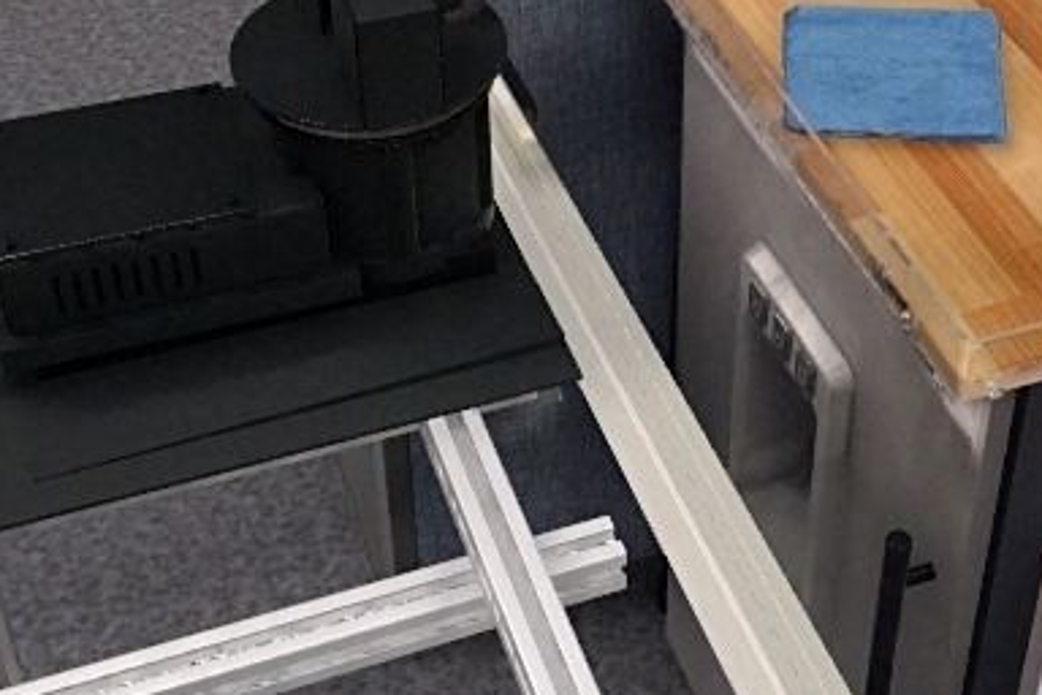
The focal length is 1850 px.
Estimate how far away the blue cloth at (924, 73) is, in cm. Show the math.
True size ≈ 10.4 cm
Edge pixels: (784, 70), (1001, 76)
Apparent size = sqrt((1001 - 784)^2 + (76 - 70)^2) = 217 px
Distance = focal length * true size / apparent size = 1850 * 10.4 / 217 = 88.7 cm
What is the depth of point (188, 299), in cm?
70.0
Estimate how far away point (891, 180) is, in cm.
82.9
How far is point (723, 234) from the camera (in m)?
1.027
